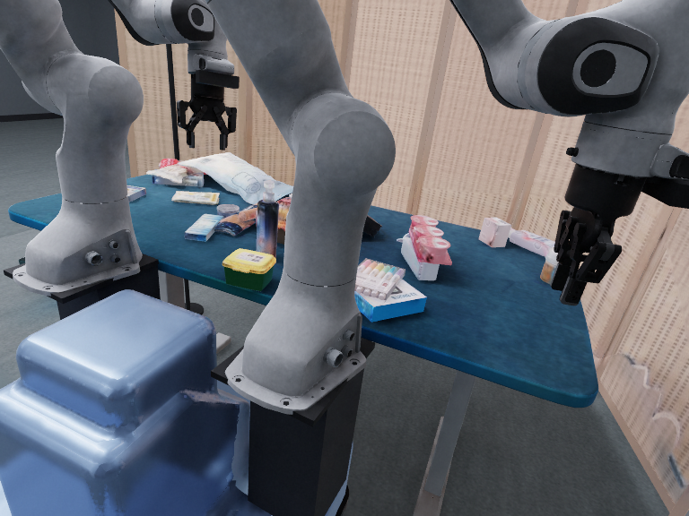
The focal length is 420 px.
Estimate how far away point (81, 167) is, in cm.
74.2
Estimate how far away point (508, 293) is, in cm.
95.2
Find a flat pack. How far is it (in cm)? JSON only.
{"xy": [202, 228], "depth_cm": 104.9}
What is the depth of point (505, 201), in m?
1.861
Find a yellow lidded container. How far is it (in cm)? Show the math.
Location: (259, 272)
Edges: (222, 264), (272, 274)
Size in pixels = √((272 - 222)² + (274 - 264)²) = 51 px
True size ≈ 10.0 cm
Distance = focal length × true size / size in pixels = 420 × 10.0 / 51 = 82.4 cm
